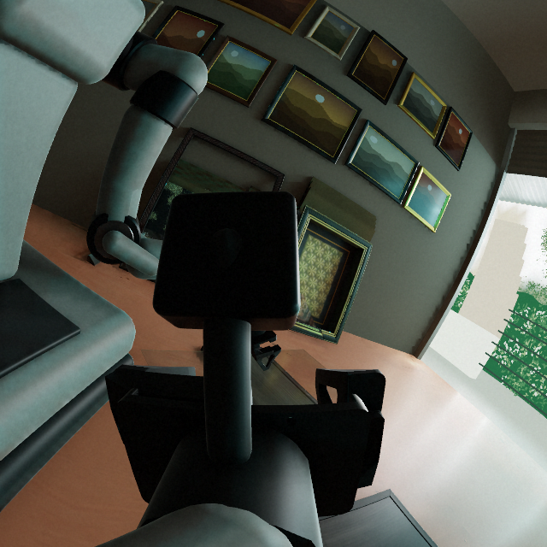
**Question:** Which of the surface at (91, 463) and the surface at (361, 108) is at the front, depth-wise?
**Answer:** The surface at (91, 463).

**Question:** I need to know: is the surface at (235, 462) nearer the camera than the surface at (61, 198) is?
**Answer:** Yes.

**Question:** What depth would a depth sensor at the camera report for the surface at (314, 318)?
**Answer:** 148.7 cm.

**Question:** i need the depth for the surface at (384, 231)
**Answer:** 165.0 cm.

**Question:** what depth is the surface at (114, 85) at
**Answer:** 30.8 cm.

